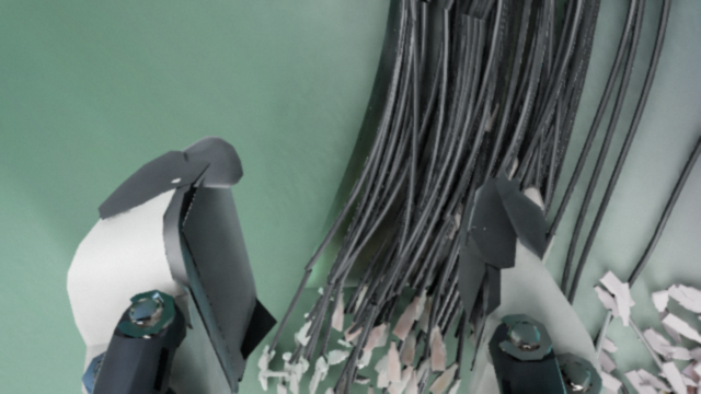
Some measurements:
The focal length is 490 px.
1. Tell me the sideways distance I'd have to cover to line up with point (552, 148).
3.7 in to the right
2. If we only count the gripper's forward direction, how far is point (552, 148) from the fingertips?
4.0 in
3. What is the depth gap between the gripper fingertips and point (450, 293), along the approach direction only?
2.6 in
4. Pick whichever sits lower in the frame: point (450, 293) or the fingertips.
Point (450, 293)
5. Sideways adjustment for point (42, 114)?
7.4 in to the left
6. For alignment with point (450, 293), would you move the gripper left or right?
Right
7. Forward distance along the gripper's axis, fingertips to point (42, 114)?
5.6 in
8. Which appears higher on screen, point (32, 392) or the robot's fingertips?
The robot's fingertips
